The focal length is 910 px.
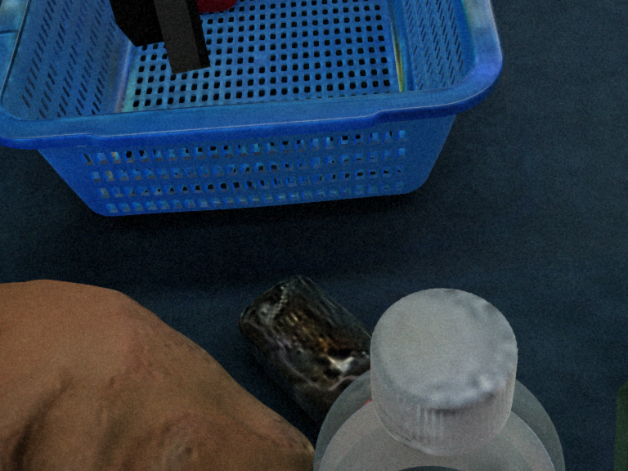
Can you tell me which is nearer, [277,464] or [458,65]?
[277,464]

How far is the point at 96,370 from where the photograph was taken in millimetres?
316

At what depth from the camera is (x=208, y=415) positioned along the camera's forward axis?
0.32m

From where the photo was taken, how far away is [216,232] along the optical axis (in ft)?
1.72

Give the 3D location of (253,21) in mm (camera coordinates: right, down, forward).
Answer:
(-42, -150, 643)

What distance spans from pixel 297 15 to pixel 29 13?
0.20 m

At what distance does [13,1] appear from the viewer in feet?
1.66

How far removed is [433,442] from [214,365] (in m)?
0.18

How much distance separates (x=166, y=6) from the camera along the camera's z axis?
14.6 cm

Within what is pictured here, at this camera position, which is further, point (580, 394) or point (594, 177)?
point (594, 177)

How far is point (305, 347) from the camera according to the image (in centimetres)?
42.9

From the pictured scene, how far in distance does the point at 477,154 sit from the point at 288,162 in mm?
115

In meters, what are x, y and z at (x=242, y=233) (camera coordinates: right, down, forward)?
(-0.041, -0.001, 0.522)

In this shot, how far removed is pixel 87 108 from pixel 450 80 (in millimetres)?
222

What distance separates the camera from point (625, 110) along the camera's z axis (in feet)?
1.85

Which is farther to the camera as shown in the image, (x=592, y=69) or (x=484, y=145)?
(x=592, y=69)

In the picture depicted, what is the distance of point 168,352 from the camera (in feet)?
1.12
